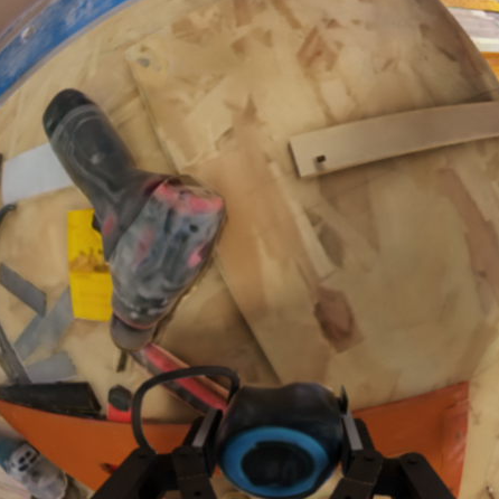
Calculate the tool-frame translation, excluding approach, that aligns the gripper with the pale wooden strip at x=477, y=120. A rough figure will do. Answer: right: 16 centimetres, then up: 21 centimetres
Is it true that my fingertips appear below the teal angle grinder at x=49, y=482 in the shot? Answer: no
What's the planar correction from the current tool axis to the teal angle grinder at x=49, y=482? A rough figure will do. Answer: left: 32 centimetres, then down: 21 centimetres
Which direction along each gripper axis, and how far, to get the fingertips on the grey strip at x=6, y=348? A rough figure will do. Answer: left: 37 centimetres, then down: 3 centimetres, then forward: 9 centimetres
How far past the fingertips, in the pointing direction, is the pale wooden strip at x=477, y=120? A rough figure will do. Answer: 6 centimetres
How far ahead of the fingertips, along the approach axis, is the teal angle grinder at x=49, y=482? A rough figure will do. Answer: 5 centimetres
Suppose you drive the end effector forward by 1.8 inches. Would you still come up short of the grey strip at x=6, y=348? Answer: yes
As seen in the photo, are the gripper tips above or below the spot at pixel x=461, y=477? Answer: above
